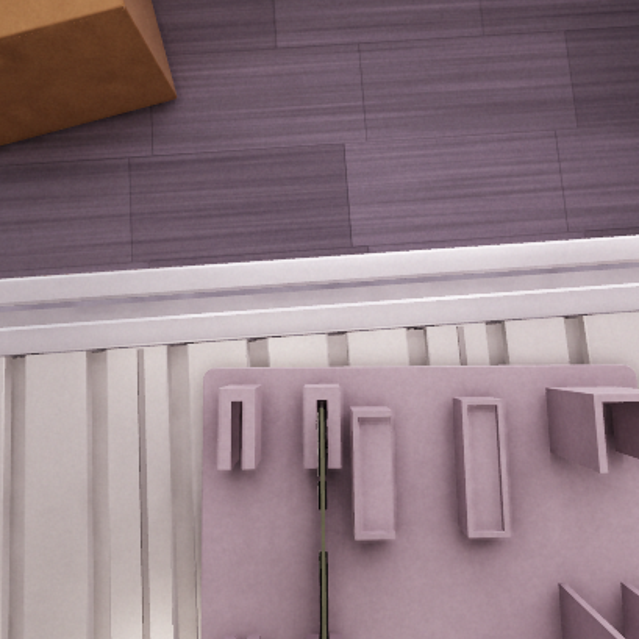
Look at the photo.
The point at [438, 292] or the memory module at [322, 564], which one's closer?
The memory module at [322, 564]
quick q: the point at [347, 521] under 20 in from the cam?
Yes
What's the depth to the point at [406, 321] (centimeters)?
23.4 cm
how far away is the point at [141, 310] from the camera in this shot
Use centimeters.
24.8 cm
